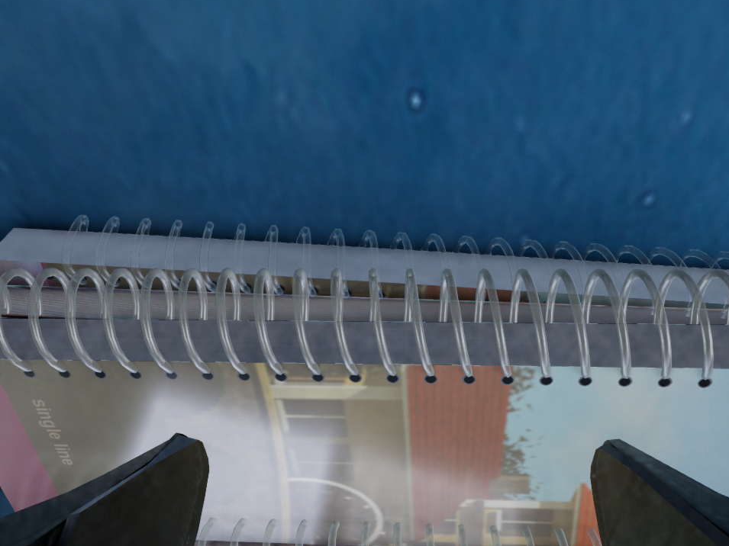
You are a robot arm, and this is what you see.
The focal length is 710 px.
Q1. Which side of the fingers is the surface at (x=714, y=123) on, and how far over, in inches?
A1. Right by 3.5 inches.

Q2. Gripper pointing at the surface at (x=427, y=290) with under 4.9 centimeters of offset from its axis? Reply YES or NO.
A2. YES.

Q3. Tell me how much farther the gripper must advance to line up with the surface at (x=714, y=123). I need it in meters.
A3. 0.099 meters.

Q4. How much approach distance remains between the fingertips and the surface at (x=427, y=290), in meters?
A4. 0.075 meters.

